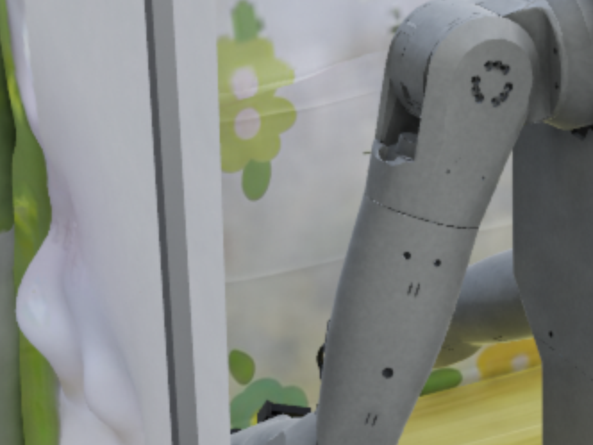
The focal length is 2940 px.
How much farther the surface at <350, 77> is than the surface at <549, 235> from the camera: 0.66 m.
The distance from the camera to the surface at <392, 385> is 2.76 m.
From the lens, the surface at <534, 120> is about 2.77 m away.
